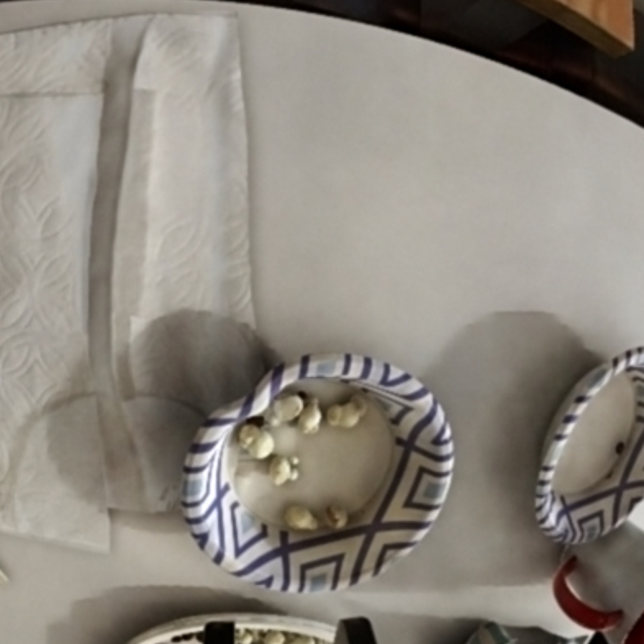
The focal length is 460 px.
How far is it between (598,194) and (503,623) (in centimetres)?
36.0

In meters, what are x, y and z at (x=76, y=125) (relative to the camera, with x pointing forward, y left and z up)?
(0.206, 0.127, 0.106)

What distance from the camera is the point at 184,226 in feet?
0.749

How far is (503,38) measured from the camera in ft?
2.596

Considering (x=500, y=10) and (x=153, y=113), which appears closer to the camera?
(x=153, y=113)

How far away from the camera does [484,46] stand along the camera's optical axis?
85.0 cm

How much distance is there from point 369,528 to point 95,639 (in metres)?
0.234

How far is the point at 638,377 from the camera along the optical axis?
0.304m

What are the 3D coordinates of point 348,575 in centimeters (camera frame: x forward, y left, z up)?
(25.0, -2.1, -15.0)

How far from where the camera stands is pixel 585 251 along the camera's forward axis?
11.12 inches

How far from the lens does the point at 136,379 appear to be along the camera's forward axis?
234 millimetres

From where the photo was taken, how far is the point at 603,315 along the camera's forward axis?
0.295 m

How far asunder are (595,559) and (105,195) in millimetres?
427

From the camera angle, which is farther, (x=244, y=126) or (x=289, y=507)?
(x=289, y=507)

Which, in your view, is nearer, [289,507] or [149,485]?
[149,485]

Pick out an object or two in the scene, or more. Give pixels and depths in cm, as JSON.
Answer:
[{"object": "patterned bowl", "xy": [405, 484], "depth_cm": 26.9}, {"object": "large white paper towel", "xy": [174, 194], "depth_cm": 22.2}]

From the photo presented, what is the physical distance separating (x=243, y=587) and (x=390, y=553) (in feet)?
0.356

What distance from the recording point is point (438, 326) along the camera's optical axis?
27.0 centimetres
